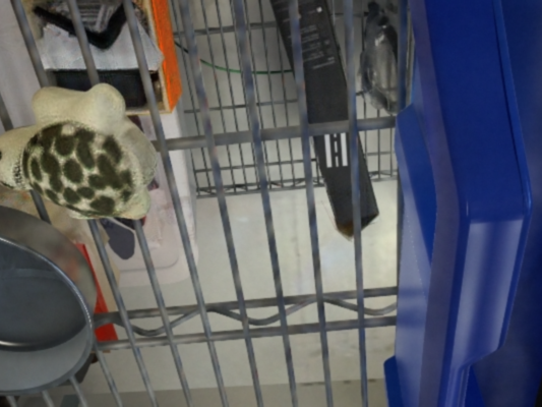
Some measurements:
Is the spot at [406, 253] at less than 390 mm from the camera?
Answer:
Yes
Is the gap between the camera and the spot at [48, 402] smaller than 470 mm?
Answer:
Yes
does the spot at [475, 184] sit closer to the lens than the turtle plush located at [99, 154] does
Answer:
Yes
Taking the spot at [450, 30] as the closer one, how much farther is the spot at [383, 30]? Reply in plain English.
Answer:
Seen from the camera, the spot at [383, 30] lies further off than the spot at [450, 30] by about 653 mm.
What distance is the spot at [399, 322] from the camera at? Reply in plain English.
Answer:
From the viewpoint of this photo, the spot at [399, 322] is 260 mm away.
